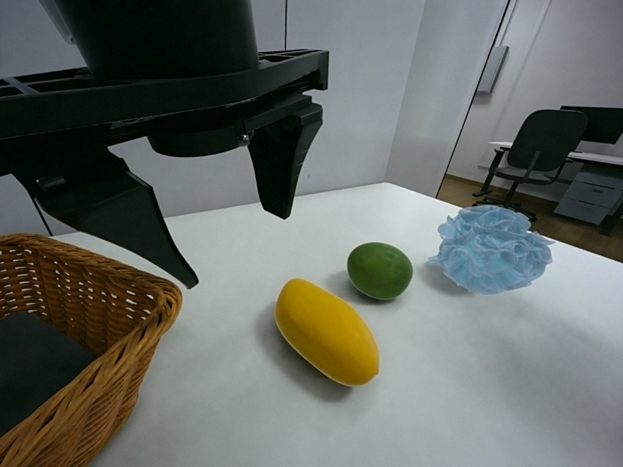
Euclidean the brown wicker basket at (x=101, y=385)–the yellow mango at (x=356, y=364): 14.8 cm
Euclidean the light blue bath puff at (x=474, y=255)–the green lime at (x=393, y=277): 11.0 cm
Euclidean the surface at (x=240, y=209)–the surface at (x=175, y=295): 36.8 cm
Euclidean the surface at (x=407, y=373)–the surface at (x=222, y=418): 16.0 cm
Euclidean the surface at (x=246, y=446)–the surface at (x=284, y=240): 28.1 cm
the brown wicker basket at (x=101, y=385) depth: 10.6 cm
